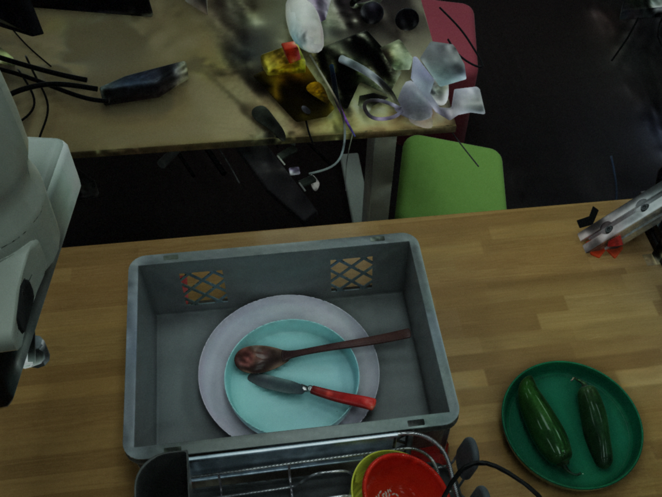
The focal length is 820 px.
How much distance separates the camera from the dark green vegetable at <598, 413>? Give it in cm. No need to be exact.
108 cm
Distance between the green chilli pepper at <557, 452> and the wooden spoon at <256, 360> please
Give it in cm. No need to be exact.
42 cm
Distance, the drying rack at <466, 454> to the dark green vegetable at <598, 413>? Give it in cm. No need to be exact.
24 cm
